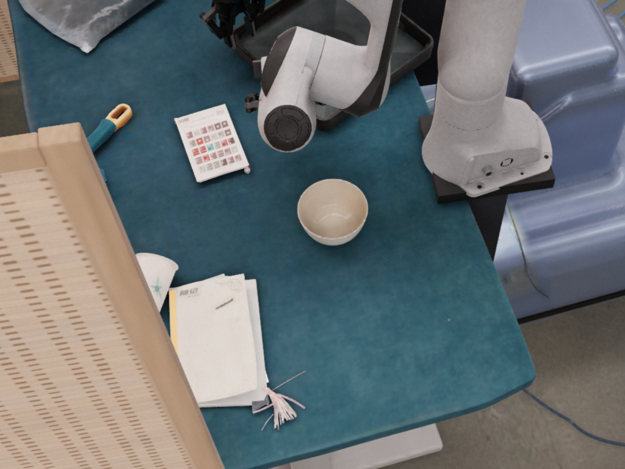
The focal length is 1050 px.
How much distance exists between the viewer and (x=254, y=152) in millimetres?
1887

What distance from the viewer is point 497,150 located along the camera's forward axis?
1746 mm

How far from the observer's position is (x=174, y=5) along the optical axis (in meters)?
2.072

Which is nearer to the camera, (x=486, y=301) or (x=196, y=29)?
(x=486, y=301)

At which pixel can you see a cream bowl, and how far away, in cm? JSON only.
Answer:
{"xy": [338, 203], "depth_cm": 180.6}

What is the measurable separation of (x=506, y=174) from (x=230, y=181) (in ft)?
1.578

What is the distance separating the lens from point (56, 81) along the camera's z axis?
6.524 ft

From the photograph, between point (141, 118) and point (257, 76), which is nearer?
point (257, 76)

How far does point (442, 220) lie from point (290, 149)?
1.261 feet

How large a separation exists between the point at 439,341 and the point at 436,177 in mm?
297

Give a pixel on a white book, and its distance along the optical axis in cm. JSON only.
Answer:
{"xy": [204, 342], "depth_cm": 168.9}

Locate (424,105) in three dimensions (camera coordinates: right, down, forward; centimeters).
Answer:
(20.4, -23.6, 192.3)

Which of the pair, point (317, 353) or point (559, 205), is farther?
point (559, 205)

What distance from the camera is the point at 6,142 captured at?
0.719m

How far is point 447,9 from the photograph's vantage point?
1.483 m

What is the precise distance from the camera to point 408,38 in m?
2.000

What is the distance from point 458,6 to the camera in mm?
1458

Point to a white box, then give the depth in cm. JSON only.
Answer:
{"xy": [207, 143], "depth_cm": 188.1}

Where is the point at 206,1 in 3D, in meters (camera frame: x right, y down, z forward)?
(-0.208, -0.458, 2.074)

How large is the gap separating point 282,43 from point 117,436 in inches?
24.50
